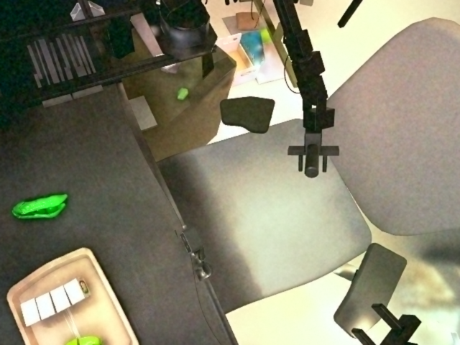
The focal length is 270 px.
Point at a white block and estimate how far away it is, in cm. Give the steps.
Pixel: (58, 296)
Opposite edges: (55, 288), (65, 308)
Size in pixels = sqrt((65 - 55)^2 + (308 - 288)^2) = 22 px
Actual size ≈ 3.7 cm
Depth = focal length * actual size / size in pixels = 270 * 3.7 / 22 = 45.4 cm
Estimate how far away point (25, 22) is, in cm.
65.4
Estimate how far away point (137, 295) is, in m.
0.51
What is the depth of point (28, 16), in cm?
64.4
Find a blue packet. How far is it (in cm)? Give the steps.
Pixel: (253, 52)
Opposite edges: (245, 51), (263, 47)
Size in pixels = sqrt((263 - 245)^2 + (51 - 47)^2) = 18 px
Actual size ≈ 11.3 cm
Depth = focal length * actual size / size in pixels = 270 * 11.3 / 18 = 169.5 cm
